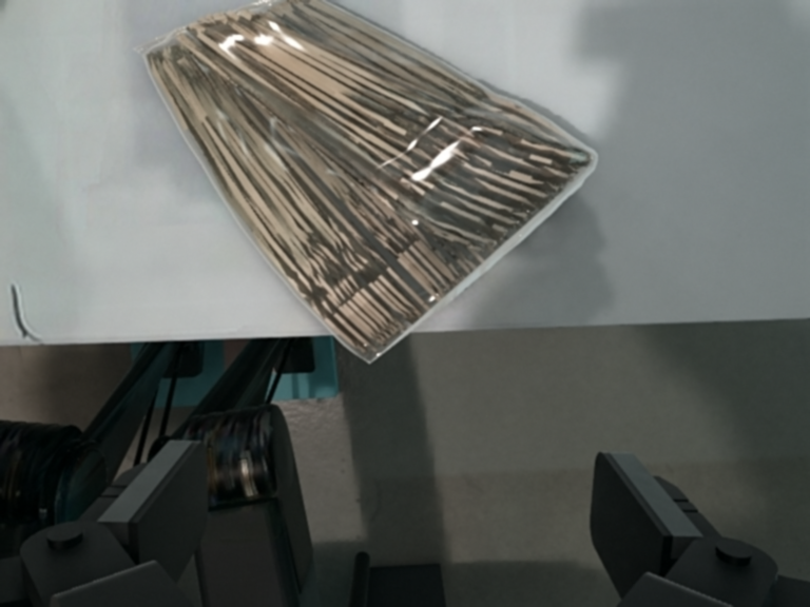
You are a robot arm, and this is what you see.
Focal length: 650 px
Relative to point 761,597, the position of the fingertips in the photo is higher.
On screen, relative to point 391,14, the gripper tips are lower.
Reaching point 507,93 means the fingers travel 6 cm right, 12 cm up and 24 cm forward.
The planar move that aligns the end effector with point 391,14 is 1 cm left and 16 cm up.
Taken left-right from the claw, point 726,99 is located 18 cm right.
